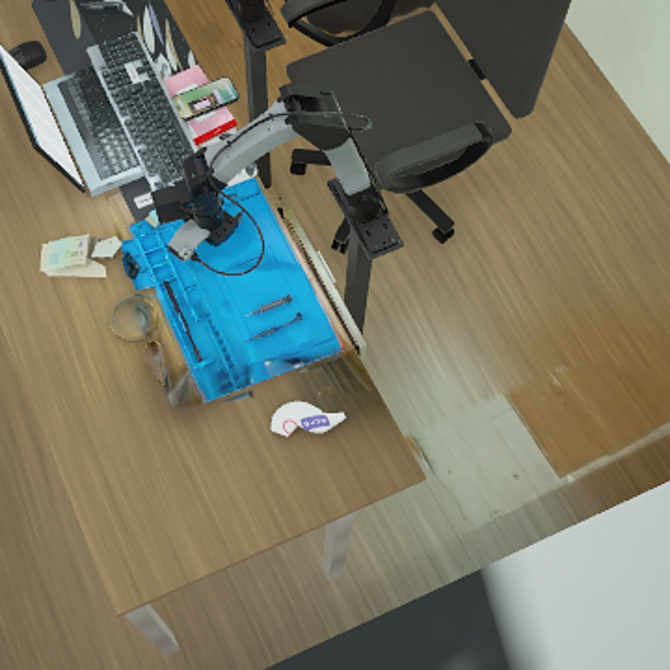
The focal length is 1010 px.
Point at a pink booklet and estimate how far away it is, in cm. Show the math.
Pixel: (200, 127)
Endpoints: (190, 134), (230, 114)
Span in pixels = sqrt((230 - 190)**2 + (134 - 114)**2) = 45 px
Physical span ~ 10.4 cm
Distance from the camera = focal length * physical span / span in pixels = 1010 * 10.4 / 45 = 233.4 cm
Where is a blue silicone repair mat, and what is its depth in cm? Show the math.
Pixel: (220, 309)
Endpoints: (169, 323), (296, 256)
Span in pixels = sqrt((296 - 169)**2 + (323 - 256)**2) = 144 px
Physical span ~ 30.4 cm
Distance from the camera = focal length * physical span / span in pixels = 1010 * 30.4 / 144 = 213.2 cm
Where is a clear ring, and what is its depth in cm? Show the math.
Pixel: (136, 317)
Endpoints: (107, 318), (161, 318)
Span in pixels = 161 - 107 = 54 px
Physical span ~ 11.2 cm
Distance from the camera = focal length * physical span / span in pixels = 1010 * 11.2 / 54 = 209.5 cm
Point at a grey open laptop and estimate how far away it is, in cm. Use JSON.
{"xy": [90, 147], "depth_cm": 224.2}
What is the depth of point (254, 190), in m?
2.211
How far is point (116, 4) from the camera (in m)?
2.437
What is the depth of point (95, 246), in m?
2.132
